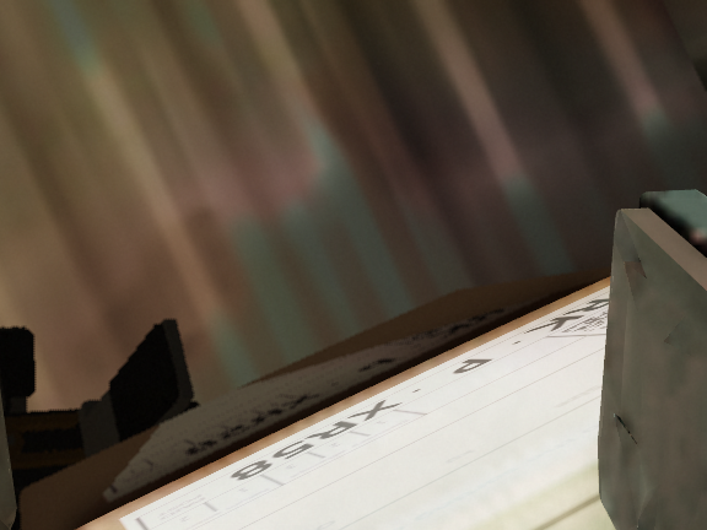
Operator: Is my end effector aligned on the point at (57, 317) inside 30 millimetres?
Robot: nope
Operator: Which way is the point at (673, 64) from the fingertips, left or right, and how far (millimetres)? Tell me briefly.
Robot: My estimate is 79 millimetres right.
Operator: How far is the point at (107, 480) laterally from where the fingertips are (millimetres)? Tell me briefly.
Robot: It comes to 31 millimetres left.
Operator: What forward distance along the tool axis separates the fingertips from the point at (673, 64) (millimetres)? Tell me briefly.
Robot: Still 145 millimetres.
Operator: The point at (57, 317): still ahead of the fingertips after they advance 40 millimetres in the direction they face?
Robot: yep
Operator: What's the forward offset of the point at (107, 480) from the fingertips along the tool axis (millimetres)? Tell me briefly.
Robot: Roughly 83 millimetres.
